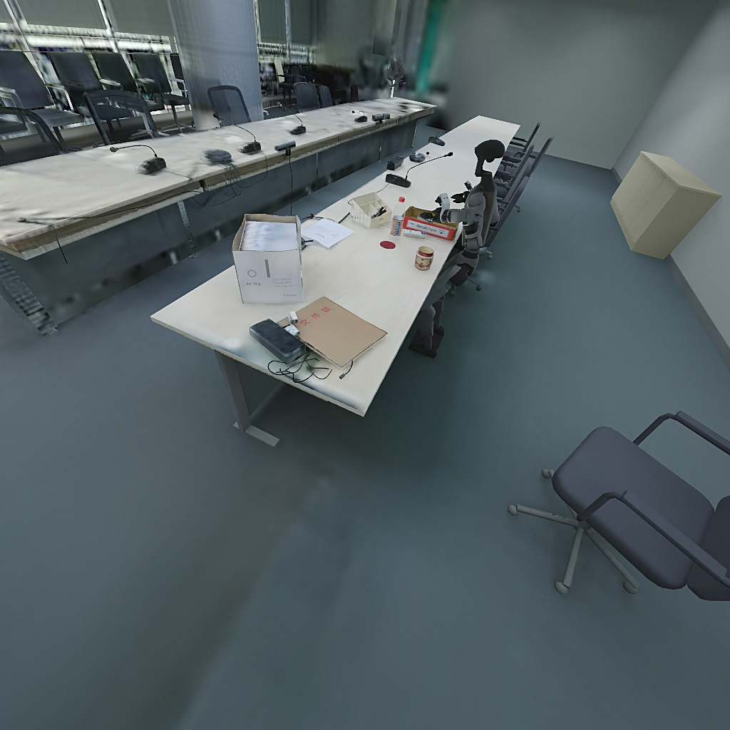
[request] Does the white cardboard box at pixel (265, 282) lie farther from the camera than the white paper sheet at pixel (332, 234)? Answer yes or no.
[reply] No
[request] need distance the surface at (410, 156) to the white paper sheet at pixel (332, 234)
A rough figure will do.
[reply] The surface at (410, 156) and the white paper sheet at pixel (332, 234) sit about 195 centimeters from each other.
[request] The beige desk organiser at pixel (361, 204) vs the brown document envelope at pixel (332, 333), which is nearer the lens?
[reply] In the depth comparison of the beige desk organiser at pixel (361, 204) and the brown document envelope at pixel (332, 333), the closer one is the brown document envelope.
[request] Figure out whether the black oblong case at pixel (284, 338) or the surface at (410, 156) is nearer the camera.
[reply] Looking at the surface at (410, 156) and the black oblong case at pixel (284, 338), the camera sits closer to the black oblong case at pixel (284, 338).
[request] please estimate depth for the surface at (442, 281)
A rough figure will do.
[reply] The distance from the camera to the surface at (442, 281) is 181 centimeters.
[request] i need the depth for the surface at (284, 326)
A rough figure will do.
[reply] The distance from the camera to the surface at (284, 326) is 111 centimeters.
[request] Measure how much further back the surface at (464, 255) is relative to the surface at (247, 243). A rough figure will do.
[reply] Behind the surface at (247, 243), at a greater camera distance, sits the surface at (464, 255), by 64 centimeters.
